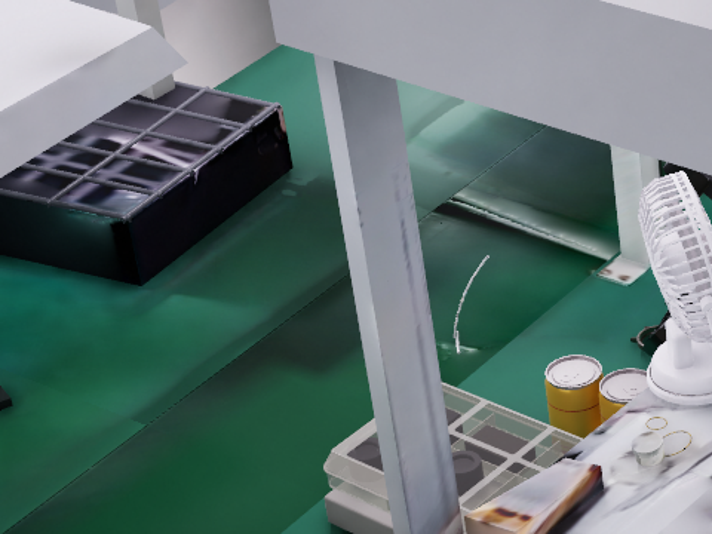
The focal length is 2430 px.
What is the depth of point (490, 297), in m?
2.638
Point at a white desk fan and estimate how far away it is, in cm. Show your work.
Pixel: (677, 376)
Endpoints: (685, 175), (698, 404)
Size in pixels = sqrt((698 - 685)^2 + (404 - 175)^2) = 229 px
True size: about 21.3 cm
Distance from the camera = focal length * true size / size in pixels = 2430 * 21.3 / 229 = 226.0 cm
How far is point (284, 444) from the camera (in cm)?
244.9
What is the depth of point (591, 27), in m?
1.548
